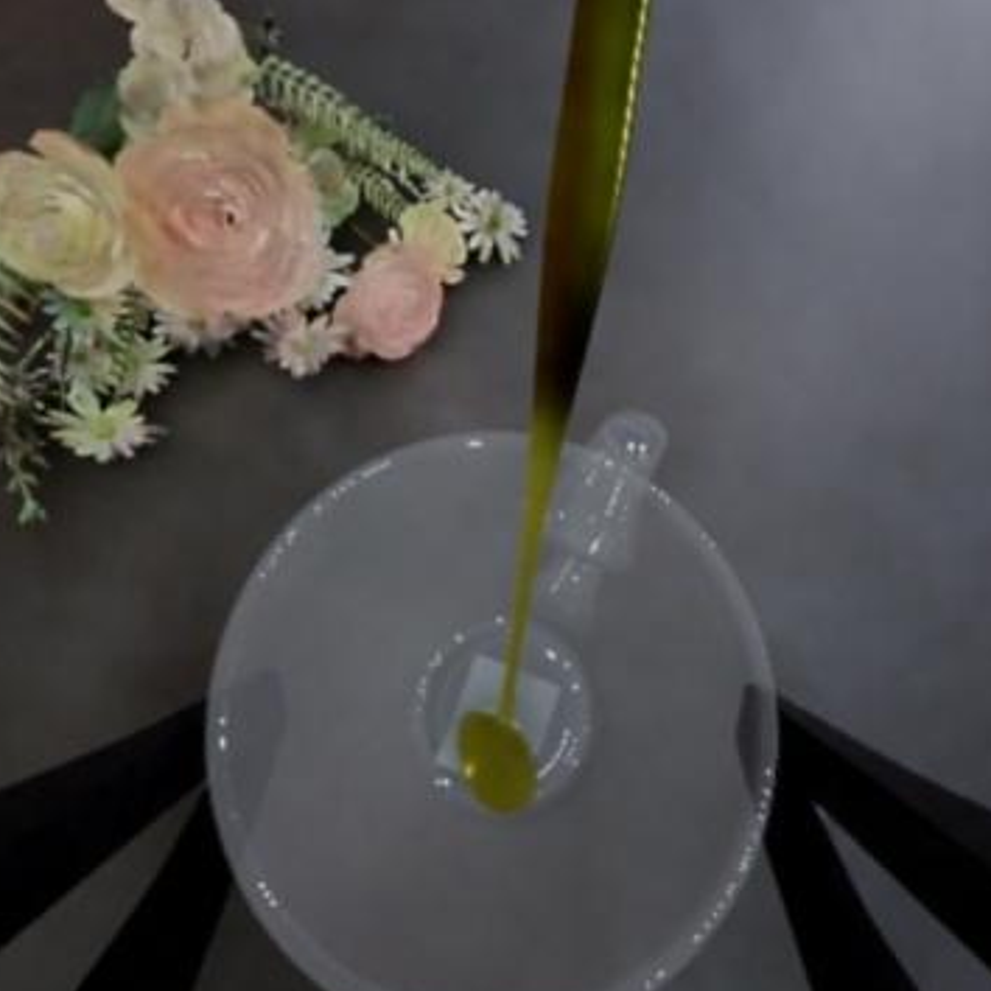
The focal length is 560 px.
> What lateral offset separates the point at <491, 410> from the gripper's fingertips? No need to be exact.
left: 0.01 m
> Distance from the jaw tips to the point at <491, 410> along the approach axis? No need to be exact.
0.13 m
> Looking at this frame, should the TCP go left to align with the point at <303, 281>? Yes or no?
yes
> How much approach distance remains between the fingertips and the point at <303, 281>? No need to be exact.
0.12 m
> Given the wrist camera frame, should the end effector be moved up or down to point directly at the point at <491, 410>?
up
